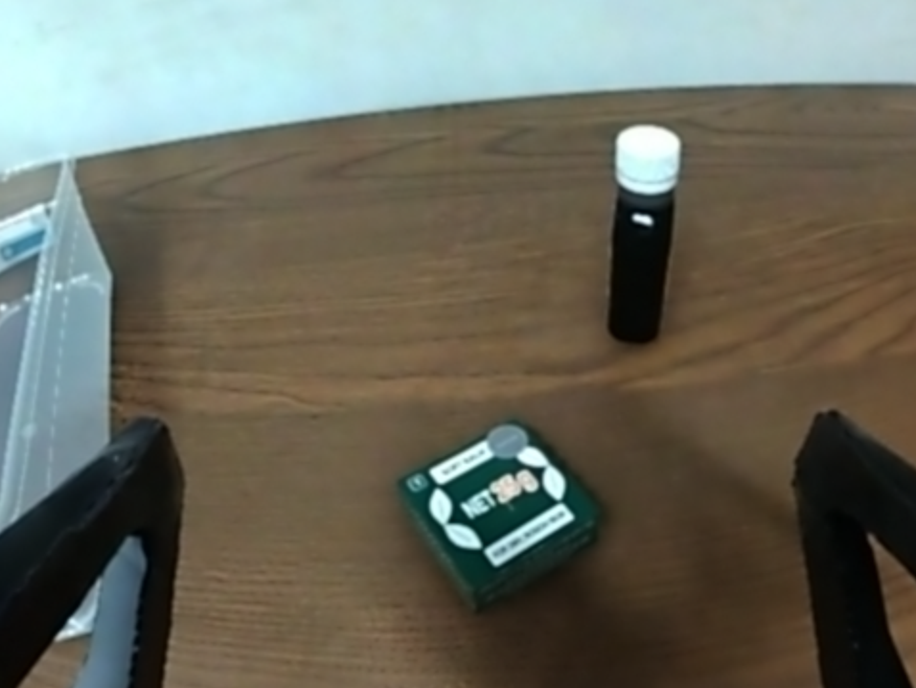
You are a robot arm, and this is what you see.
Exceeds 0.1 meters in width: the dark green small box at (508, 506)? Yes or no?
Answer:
No
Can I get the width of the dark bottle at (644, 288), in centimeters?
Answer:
3.1
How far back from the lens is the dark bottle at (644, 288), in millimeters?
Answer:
323
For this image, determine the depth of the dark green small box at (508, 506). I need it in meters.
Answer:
0.260
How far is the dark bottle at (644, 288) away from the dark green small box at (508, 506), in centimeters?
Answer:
13.0
